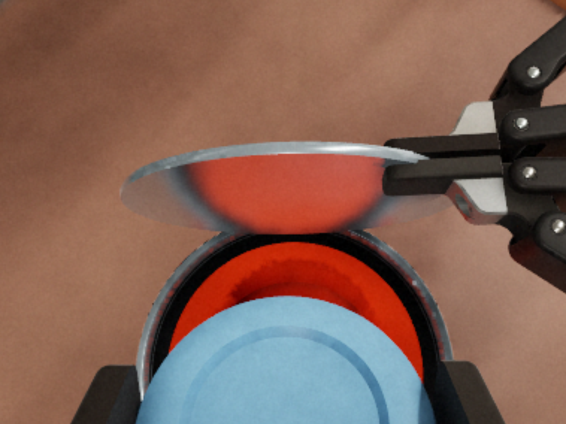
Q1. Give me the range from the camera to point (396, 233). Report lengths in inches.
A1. ~20.1 inches

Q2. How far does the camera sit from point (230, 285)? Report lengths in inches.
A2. ~17.0 inches

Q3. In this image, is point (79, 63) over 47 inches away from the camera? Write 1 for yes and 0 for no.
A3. 0

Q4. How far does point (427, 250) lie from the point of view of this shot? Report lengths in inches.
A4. ~19.9 inches

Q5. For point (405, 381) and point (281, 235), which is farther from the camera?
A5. point (281, 235)

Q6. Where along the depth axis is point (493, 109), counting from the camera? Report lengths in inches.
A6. ~7.0 inches

